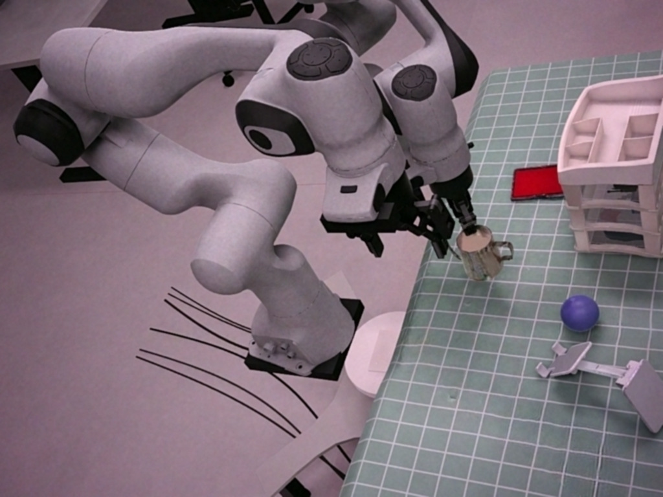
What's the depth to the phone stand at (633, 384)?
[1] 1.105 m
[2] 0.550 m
1

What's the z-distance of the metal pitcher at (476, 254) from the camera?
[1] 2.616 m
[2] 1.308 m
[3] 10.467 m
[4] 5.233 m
2

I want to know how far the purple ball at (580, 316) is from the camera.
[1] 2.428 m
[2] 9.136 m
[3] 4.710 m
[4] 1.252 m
4

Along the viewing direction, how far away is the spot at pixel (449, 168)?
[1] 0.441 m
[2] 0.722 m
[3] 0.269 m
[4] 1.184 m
4

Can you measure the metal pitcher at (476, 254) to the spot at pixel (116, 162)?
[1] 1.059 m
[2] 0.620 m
2

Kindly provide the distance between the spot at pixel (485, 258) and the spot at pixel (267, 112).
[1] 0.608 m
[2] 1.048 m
1

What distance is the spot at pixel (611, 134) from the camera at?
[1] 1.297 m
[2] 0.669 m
1

